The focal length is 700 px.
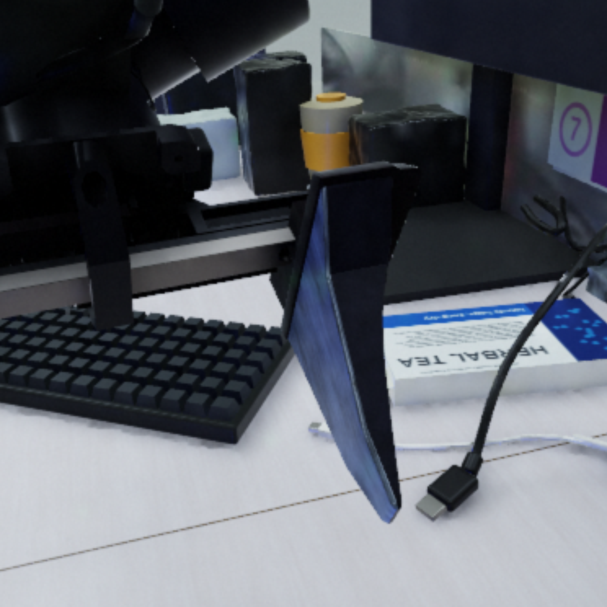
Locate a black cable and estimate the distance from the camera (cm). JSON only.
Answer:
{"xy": [456, 493], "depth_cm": 41.0}

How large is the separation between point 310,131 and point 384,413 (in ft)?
2.721

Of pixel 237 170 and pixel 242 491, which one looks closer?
pixel 242 491

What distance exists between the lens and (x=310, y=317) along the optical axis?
0.188 meters

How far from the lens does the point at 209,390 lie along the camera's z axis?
498 millimetres

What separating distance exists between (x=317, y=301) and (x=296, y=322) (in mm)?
24

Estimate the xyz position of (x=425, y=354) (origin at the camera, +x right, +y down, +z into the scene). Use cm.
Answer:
(9.1, 3.9, 53.0)

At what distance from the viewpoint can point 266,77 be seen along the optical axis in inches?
36.52

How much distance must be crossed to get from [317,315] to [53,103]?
0.286ft

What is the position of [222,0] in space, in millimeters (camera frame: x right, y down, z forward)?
(-25, -91, 214)

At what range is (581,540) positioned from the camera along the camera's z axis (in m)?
0.389

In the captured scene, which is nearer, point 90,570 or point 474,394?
point 90,570

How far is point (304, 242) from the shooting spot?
7.28 inches

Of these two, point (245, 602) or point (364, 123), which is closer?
point (245, 602)

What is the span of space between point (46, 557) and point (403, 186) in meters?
0.322

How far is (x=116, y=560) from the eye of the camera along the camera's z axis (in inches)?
15.15

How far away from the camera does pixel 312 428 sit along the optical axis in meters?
0.483

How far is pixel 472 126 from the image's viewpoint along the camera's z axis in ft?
2.820
